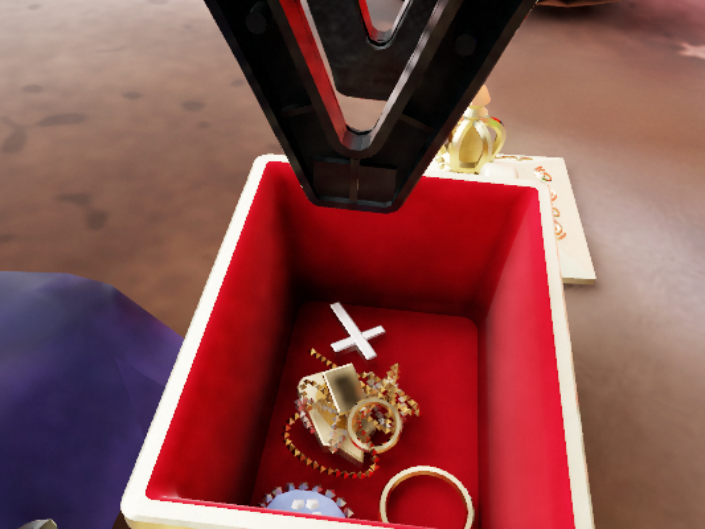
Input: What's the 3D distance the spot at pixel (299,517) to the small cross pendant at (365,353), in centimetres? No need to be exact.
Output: 7
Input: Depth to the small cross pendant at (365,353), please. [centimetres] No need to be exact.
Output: 16
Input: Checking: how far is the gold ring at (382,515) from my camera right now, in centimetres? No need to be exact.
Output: 13
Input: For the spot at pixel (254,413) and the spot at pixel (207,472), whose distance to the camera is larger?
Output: spot at pixel (254,413)
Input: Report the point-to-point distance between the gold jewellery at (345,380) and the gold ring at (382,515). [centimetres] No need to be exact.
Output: 3
